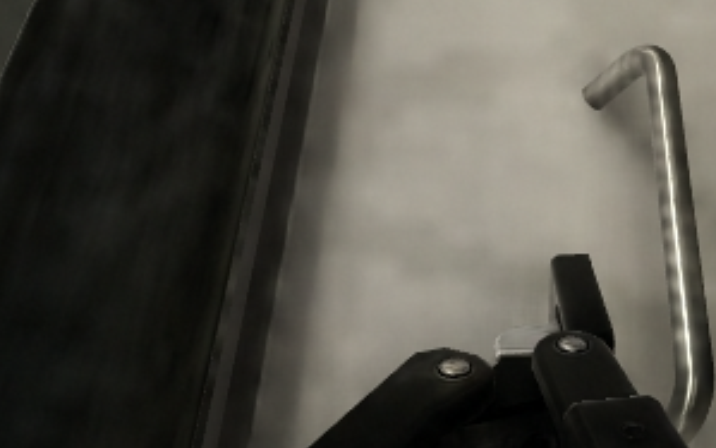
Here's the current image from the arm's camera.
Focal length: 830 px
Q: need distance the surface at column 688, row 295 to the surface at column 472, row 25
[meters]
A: 0.091 m.
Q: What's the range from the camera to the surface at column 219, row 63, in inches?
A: 6.2 in.
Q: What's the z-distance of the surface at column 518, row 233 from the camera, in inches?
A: 7.3 in.
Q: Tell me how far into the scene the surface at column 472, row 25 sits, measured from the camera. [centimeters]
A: 21.2 cm.
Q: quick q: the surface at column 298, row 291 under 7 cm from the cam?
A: No.
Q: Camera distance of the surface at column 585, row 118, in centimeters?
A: 21.7 cm.
